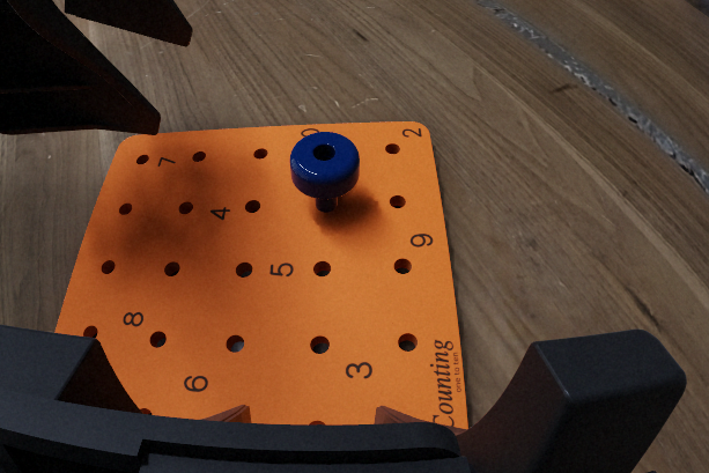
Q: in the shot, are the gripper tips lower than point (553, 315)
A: Yes.
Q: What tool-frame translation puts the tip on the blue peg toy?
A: Move 0.010 m right, 0.051 m up and 0.094 m forward.
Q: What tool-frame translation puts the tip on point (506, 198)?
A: Move 0.111 m right, 0.024 m up and 0.129 m forward.
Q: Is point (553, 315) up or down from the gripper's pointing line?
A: In the tool frame, pointing straight at point (553, 315) requires the gripper to move down.
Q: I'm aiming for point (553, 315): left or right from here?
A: It's right for point (553, 315).
